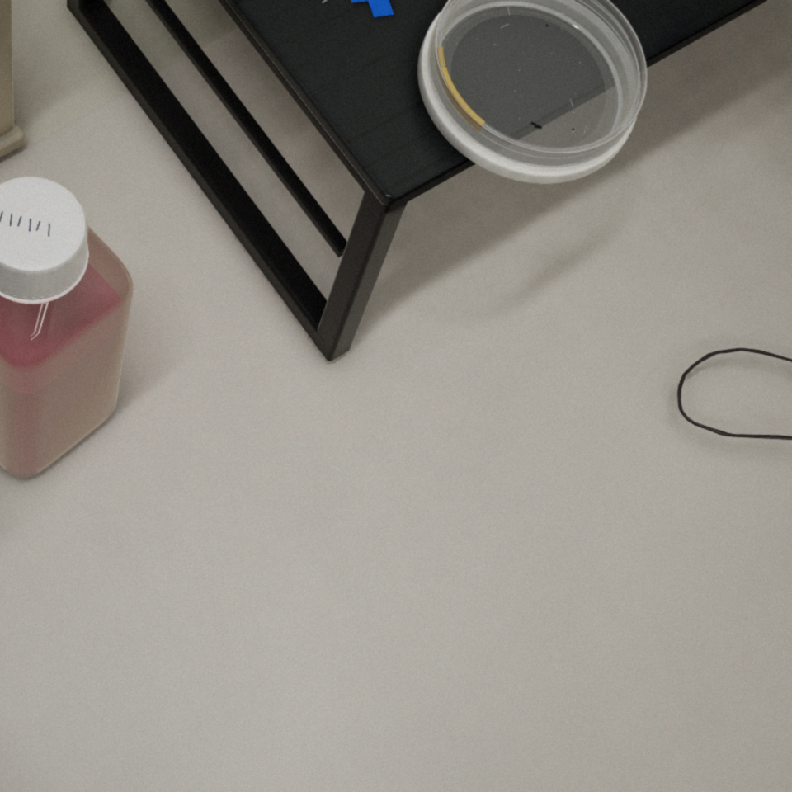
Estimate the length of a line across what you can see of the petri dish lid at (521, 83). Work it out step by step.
Physical size ≈ 8.9 cm
Edges: (432, 83), (647, 83)
Apparent size = 647 − 432 = 215 px
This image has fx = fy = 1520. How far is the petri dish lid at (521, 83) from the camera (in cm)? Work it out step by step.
Distance from the camera = focal length × physical size / apparent size = 1520 × 8.9 / 215 = 62.9 cm
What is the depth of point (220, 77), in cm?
69.5
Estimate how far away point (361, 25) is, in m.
0.63
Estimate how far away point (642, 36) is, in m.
0.66
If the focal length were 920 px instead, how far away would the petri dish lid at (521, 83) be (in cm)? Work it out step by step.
Distance from the camera = focal length × physical size / apparent size = 920 × 8.9 / 215 = 38.1 cm
